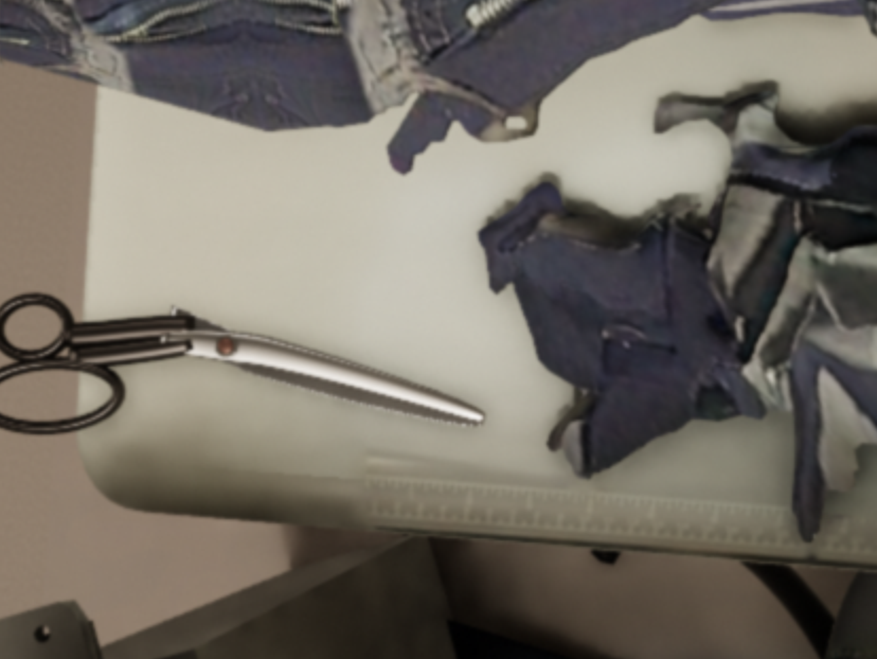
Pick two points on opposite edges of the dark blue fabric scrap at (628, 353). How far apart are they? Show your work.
Physical size ≈ 6.7 cm
Edge pixels: (551, 370), (715, 336)
Size in pixels = √((715 - 551)² + (370 - 336)²) = 167 px
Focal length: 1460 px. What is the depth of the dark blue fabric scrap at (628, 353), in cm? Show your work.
Distance = focal length × physical size / size in pixels = 1460 × 6.7 / 167 = 58.6 cm
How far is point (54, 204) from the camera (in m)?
1.521
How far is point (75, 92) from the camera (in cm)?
153.2
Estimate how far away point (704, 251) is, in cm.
58.4
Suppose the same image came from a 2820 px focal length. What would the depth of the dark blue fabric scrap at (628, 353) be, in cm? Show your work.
Distance = focal length × physical size / size in pixels = 2820 × 6.7 / 167 = 113.1 cm
